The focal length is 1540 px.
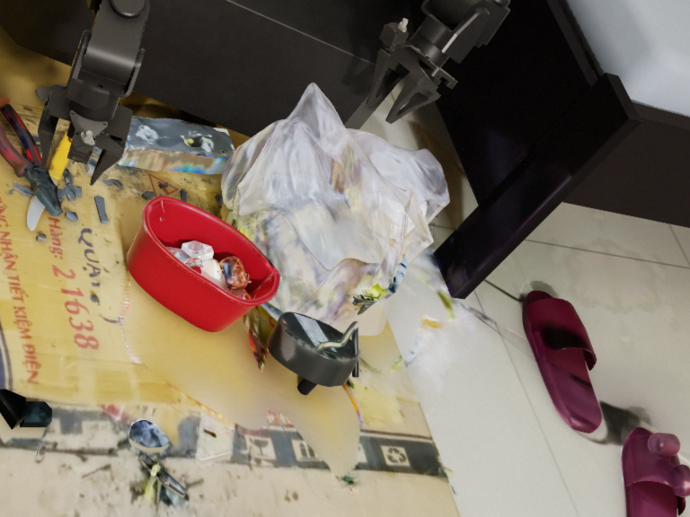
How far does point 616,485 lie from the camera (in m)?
2.309

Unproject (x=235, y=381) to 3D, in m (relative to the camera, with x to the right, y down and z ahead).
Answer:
(-0.141, 0.160, 1.994)

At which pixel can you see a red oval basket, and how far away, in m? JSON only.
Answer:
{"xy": [181, 295], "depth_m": 1.989}

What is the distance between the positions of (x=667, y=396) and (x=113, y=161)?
110.5 centimetres

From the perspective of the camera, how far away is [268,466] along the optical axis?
1.943m

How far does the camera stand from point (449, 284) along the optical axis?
2391mm

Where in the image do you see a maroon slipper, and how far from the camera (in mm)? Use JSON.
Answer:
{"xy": [555, 335], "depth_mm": 2388}

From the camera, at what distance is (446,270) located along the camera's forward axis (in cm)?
240.2

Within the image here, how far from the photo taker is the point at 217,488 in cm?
187.6

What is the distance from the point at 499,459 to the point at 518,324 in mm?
297

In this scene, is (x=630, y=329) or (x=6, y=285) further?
(x=630, y=329)

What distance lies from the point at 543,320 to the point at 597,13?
480 mm

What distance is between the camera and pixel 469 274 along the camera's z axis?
2357 millimetres

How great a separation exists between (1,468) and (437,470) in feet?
2.114

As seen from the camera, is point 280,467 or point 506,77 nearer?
point 280,467

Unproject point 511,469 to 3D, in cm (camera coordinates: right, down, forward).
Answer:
(23.8, 30.2, 220.8)

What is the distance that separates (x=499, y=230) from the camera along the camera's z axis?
2.315 meters

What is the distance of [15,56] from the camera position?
7.109 ft

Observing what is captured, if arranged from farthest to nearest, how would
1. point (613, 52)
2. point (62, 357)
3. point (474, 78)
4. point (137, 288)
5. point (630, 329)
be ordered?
1. point (630, 329)
2. point (474, 78)
3. point (613, 52)
4. point (137, 288)
5. point (62, 357)
